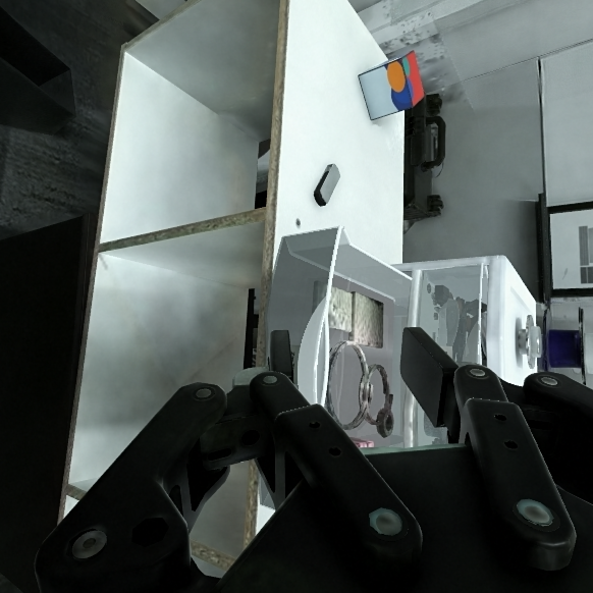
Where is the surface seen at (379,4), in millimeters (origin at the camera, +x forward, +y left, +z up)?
(1279, -257, 903)

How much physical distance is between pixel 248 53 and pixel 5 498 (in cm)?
74.2

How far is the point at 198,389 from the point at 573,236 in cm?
134.2

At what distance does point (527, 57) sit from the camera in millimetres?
1323

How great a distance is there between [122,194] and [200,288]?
0.19 meters

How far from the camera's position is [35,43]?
30.98 inches

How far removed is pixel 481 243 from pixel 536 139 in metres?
0.35

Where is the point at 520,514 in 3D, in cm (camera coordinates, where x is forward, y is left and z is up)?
(7.0, -3.7, -3.6)

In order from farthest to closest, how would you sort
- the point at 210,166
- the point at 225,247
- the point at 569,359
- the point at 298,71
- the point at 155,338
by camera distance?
the point at 569,359 → the point at 210,166 → the point at 155,338 → the point at 225,247 → the point at 298,71

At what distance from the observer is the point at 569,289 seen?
1160 millimetres

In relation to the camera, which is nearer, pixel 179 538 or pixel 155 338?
pixel 179 538

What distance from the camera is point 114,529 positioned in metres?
0.07

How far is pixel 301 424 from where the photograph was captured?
0.09 metres

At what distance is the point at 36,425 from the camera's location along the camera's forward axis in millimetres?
589

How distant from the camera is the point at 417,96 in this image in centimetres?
52.3

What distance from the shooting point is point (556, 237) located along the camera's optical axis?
3.912 ft

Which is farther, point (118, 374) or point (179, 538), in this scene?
point (118, 374)

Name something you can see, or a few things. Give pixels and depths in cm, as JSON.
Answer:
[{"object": "metal pulley", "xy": [527, 346], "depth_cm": 32.7}, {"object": "usb flash drive", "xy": [323, 195], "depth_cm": 42.3}, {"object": "mottled rectangular block", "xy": [363, 326], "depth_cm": 34.7}, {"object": "filament spool", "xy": [560, 344], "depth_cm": 96.7}, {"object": "multicoloured cube", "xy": [390, 83], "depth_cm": 50.4}]
